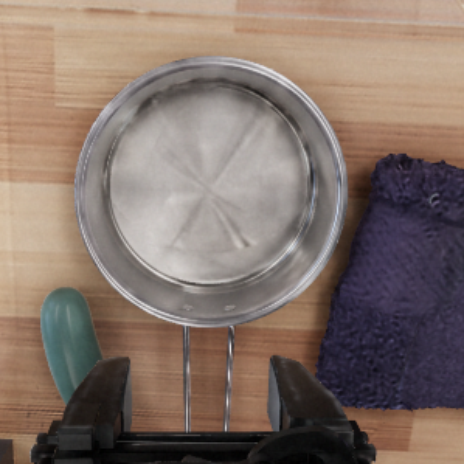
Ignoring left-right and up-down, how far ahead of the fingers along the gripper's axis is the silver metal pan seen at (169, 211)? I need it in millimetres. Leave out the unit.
38
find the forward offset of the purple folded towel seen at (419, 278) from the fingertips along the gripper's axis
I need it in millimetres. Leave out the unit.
27
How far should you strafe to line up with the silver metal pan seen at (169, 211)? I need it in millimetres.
left 13
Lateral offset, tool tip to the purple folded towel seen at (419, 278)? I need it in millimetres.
right 90
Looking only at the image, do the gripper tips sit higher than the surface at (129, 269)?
no
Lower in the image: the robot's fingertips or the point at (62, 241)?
the robot's fingertips
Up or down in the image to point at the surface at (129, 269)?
up
